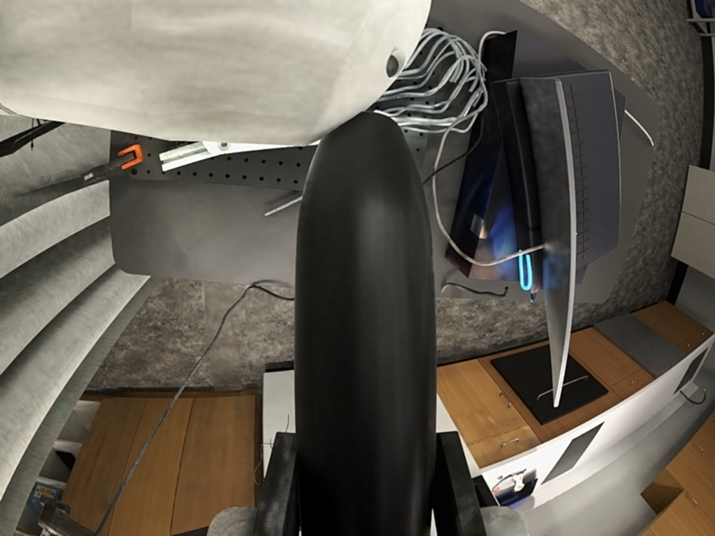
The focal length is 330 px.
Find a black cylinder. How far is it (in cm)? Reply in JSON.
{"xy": [348, 245], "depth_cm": 7.4}
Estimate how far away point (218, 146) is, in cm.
37.3
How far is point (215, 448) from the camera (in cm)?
130.7
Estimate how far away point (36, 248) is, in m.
0.397
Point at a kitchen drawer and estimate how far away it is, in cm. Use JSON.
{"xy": [484, 457], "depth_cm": 127.8}
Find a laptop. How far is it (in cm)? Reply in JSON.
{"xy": [568, 130], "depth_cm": 17.6}
